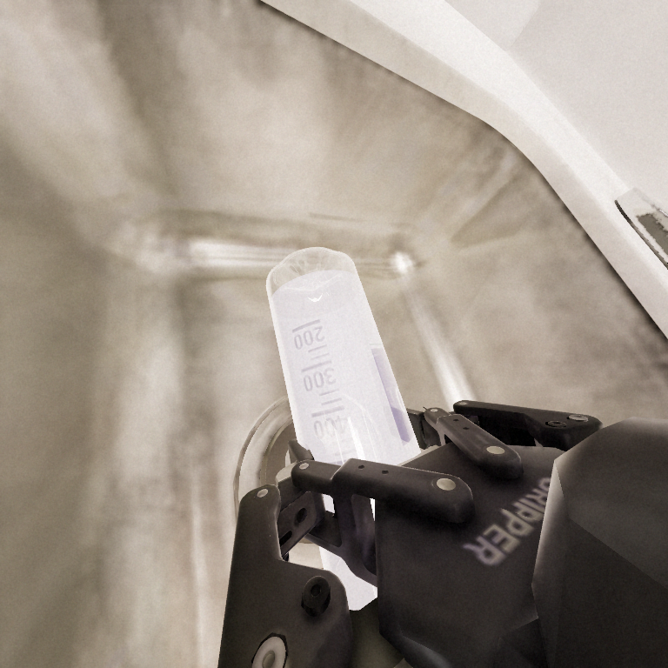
How far back from the lens is the water bottle at pixel (336, 397)? Measure in centimeters. 10.6
For this image, determine the depth of the surface at (263, 262). Measure in centimeters. 19.3
What distance is the surface at (116, 203) from the camera at? Measure in centimeters. 12.2
The surface at (116, 203) from the surface at (117, 644), distance? Measure in centimeters. 21.7
Which sits further from the lens, the surface at (617, 394) or the surface at (117, 644)? surface at (617, 394)
what depth is the surface at (348, 559) at
Measure in centimeters. 7.1
Say how far the water bottle at pixel (336, 397) is from the surface at (143, 89). Measure in centimeters. 17.0
From the camera, how far is the surface at (143, 89)? Measure in centimeters. 9.3
